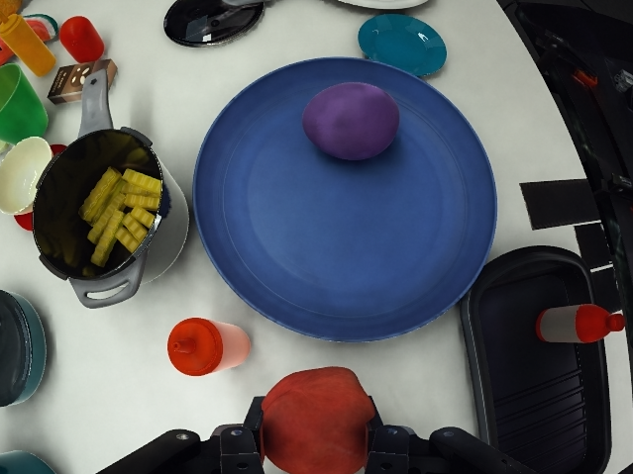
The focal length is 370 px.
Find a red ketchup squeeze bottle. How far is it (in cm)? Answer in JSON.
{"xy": [213, 347], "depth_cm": 20.0}
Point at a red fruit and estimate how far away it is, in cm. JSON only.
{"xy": [302, 428], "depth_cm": 12.6}
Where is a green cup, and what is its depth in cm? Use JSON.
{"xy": [9, 114], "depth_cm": 25.1}
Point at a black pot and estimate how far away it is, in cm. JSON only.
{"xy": [160, 251], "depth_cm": 25.4}
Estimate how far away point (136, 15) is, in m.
0.351
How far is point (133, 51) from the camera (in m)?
0.340
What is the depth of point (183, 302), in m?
0.297
